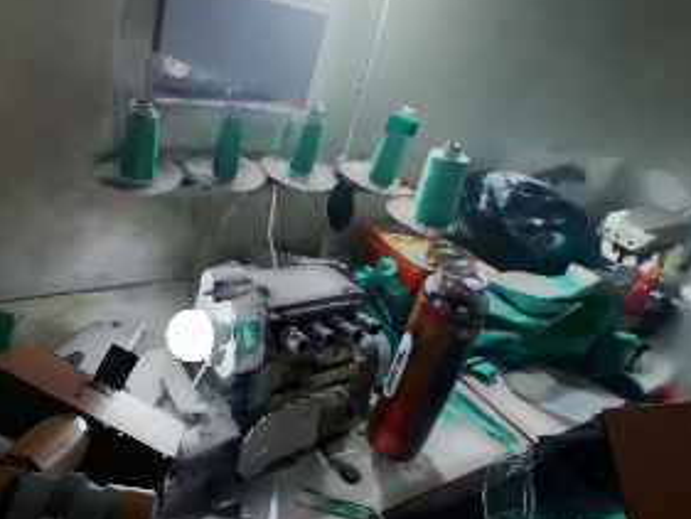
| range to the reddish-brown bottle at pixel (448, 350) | 74 centimetres |
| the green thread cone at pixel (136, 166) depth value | 82 centimetres |
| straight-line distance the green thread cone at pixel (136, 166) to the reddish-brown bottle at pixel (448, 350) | 50 centimetres |
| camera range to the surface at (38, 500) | 27 centimetres |
